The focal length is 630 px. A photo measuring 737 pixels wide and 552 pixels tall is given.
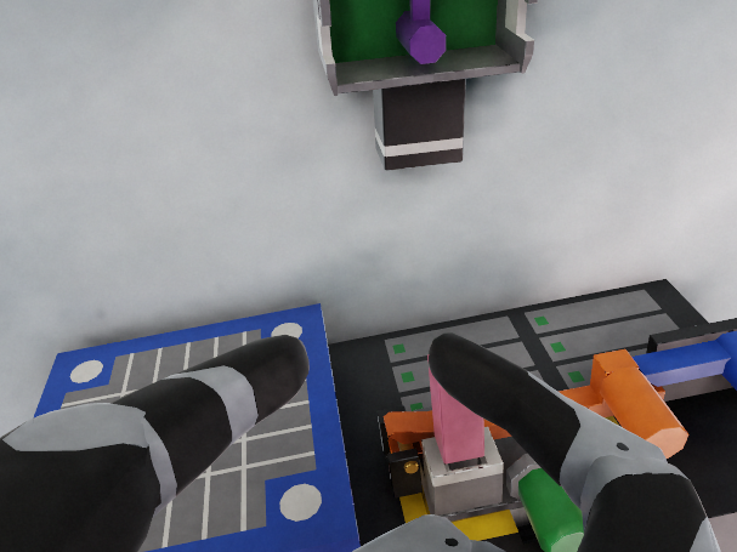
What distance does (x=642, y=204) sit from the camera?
0.287 metres

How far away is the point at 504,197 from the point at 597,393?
92mm

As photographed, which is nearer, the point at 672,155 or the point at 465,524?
the point at 465,524

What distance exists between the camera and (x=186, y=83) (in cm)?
22.5

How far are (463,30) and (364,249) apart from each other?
9.8 cm

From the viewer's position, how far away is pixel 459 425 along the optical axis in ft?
0.655

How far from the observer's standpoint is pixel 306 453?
0.213 m

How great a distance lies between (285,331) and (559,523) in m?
0.129

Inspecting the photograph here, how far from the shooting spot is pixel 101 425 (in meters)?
0.089

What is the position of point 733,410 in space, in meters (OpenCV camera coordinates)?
(0.139, 0.051, 0.242)

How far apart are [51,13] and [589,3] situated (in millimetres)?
188

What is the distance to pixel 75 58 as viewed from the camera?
0.706 ft

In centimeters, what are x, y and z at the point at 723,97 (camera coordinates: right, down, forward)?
(14.7, -7.4, 26.3)

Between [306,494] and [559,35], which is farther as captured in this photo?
[559,35]

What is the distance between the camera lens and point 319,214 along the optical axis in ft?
0.865

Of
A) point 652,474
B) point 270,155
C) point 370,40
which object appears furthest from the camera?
point 270,155

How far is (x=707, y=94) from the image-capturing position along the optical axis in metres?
0.261

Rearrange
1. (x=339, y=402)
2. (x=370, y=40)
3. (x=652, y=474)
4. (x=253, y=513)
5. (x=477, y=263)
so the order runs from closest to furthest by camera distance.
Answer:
1. (x=652, y=474)
2. (x=253, y=513)
3. (x=370, y=40)
4. (x=339, y=402)
5. (x=477, y=263)

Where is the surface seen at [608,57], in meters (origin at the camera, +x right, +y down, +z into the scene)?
(0.093, -0.085, 0.246)

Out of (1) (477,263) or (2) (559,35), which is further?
(1) (477,263)

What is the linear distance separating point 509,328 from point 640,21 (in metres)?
0.138

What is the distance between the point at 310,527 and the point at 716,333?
16.0 centimetres

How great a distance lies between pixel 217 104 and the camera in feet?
0.760
